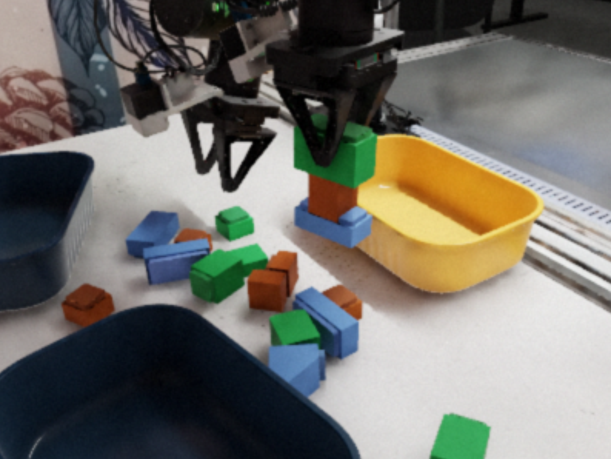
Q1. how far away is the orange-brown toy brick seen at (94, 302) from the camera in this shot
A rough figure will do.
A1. 57 cm.

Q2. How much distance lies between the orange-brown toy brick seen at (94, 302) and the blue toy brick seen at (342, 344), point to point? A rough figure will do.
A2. 23 cm.

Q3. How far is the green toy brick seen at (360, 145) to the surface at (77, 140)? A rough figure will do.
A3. 60 cm.

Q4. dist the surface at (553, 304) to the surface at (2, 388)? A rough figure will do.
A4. 46 cm.

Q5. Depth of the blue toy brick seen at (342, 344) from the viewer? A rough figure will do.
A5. 52 cm.

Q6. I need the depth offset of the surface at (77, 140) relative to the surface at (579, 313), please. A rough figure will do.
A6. 39 cm.

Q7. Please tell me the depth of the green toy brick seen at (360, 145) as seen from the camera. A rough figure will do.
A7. 51 cm.

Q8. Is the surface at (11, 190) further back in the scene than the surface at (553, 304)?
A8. Yep.

